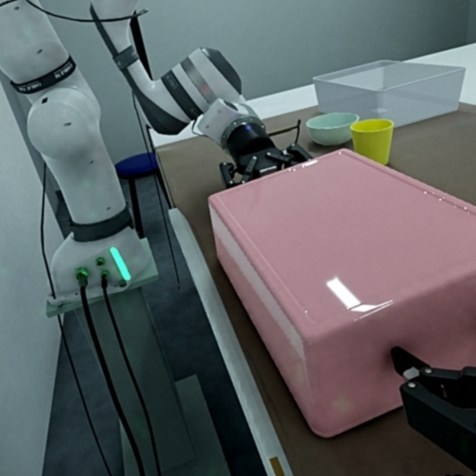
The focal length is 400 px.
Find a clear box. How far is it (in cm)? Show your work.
Pixel: (430, 89)
Endpoints: (314, 87), (459, 99)
Size in pixels = sqrt((459 - 314)**2 + (99 - 87)**2) = 145 px
True size ~ 36.7 cm
Depth = focal length * true size / size in pixels = 400 * 36.7 / 145 = 101.2 cm
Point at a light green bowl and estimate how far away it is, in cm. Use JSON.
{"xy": [332, 132], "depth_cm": 89.1}
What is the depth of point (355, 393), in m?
0.319
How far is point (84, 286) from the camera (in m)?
0.727
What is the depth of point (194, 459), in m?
1.074
